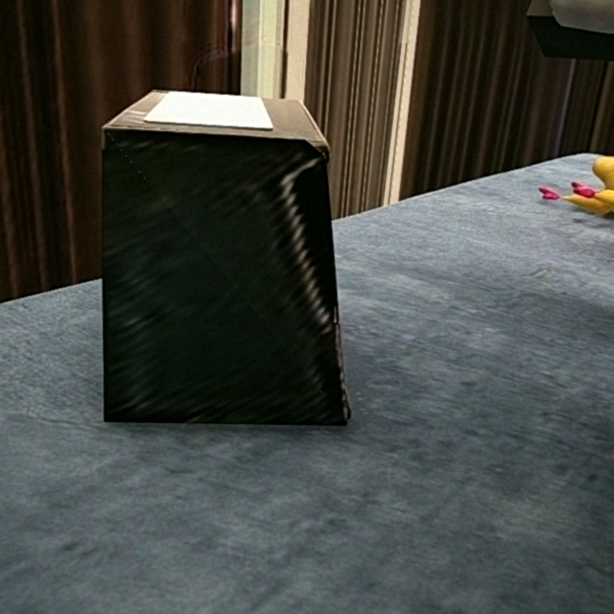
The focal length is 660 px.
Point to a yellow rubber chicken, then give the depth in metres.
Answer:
(604, 172), 0.582 metres

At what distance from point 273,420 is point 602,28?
0.541 ft

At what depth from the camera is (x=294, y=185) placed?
0.211m

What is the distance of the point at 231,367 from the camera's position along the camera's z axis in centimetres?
23.1

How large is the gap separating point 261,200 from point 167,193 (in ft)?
0.097

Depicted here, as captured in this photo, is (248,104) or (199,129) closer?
(199,129)

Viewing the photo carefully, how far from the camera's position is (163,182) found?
20.3 cm

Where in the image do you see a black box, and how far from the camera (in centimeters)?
[224,179], 20.7 centimeters

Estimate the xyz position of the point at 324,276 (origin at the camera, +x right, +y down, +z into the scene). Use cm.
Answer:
(0.6, -1.0, 22.3)

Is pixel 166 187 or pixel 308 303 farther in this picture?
pixel 308 303

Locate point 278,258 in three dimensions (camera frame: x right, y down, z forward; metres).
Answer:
(-0.009, -0.016, 0.218)

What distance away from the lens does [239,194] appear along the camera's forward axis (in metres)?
0.209

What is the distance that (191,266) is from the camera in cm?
21.5

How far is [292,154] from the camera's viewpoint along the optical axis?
208 mm

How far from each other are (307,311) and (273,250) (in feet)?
0.081

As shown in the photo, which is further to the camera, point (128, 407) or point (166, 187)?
point (128, 407)

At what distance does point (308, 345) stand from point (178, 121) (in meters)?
0.086

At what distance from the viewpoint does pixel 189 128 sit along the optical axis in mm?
207

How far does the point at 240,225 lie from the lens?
21.2cm
